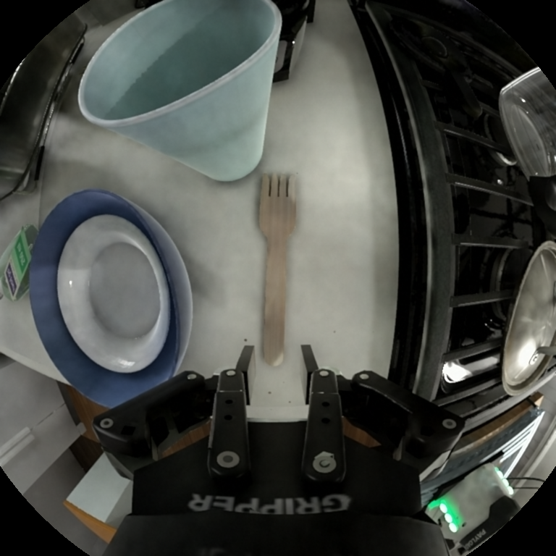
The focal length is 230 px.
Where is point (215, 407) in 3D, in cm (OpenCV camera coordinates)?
(-2.2, 4.5, 7.0)

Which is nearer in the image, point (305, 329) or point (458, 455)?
point (305, 329)

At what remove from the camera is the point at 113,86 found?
0.065m

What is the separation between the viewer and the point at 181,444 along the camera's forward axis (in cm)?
124.6

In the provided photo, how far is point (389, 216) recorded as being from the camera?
178 millimetres

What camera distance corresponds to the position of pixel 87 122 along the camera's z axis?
16.7cm

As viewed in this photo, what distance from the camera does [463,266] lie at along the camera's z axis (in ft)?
0.635

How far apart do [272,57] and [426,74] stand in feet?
0.909

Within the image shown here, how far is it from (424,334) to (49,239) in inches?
13.29

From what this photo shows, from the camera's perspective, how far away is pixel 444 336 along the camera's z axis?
15.5cm

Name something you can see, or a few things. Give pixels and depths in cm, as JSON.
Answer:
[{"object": "wooden disposable fork", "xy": [272, 213], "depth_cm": 17.7}, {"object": "stove grate", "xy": [415, 94], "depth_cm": 13.2}, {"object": "grey dish rack", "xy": [38, 171], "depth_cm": 16.9}, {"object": "teal cup", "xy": [142, 82], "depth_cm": 8.0}, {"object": "black lid", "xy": [467, 102], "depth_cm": 11.4}, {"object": "white dish", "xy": [99, 288], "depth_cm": 18.1}]

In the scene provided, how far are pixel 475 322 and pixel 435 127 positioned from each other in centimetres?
23.8

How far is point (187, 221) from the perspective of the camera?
0.181 m

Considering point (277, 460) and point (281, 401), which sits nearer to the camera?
point (277, 460)

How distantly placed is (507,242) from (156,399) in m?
0.292

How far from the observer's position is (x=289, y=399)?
19.9 cm

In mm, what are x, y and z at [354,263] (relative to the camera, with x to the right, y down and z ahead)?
(63, -12, 183)
